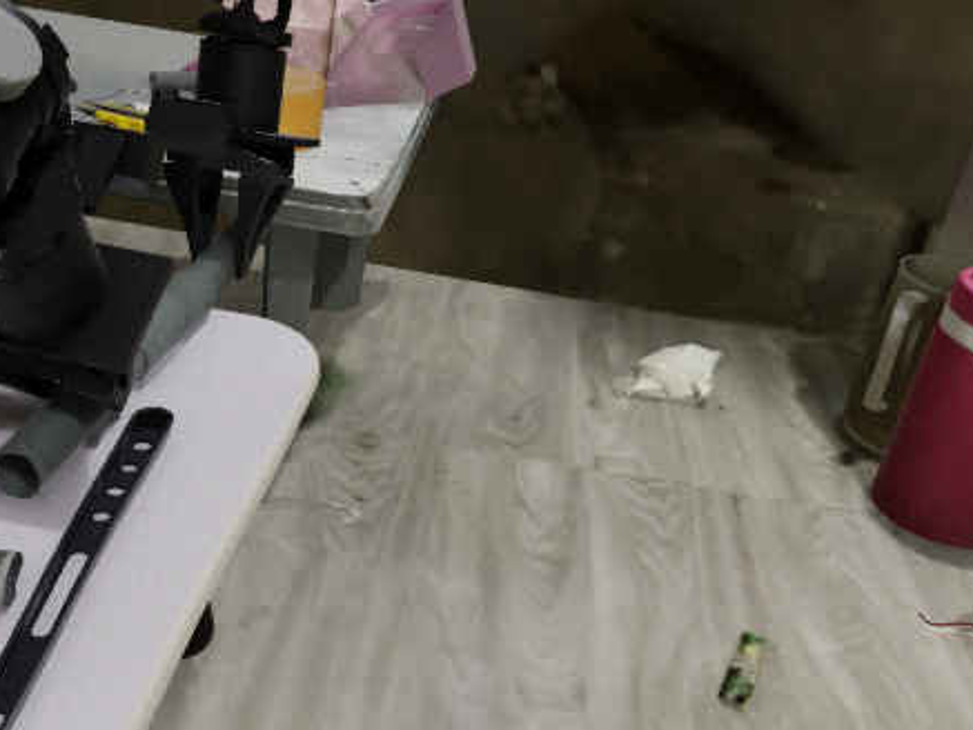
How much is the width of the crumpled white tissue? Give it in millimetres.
86 mm

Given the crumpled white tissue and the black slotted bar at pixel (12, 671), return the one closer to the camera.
the black slotted bar

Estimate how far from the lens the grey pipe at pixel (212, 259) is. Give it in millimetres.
732 mm

